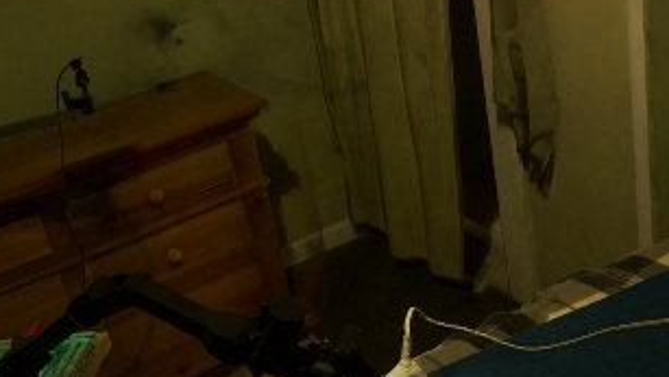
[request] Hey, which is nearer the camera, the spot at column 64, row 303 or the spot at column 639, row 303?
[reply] The spot at column 639, row 303
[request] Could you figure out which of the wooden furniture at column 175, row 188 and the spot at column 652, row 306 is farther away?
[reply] The wooden furniture at column 175, row 188
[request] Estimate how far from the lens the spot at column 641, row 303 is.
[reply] 1.66 m
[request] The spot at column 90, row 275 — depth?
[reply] 2.66 m
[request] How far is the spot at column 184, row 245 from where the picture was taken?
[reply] 2.78 m
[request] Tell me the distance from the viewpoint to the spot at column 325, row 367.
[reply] 1.39 m
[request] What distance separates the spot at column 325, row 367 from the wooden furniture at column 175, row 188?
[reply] 1.42 m
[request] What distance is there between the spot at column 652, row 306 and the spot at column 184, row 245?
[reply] 1.53 m
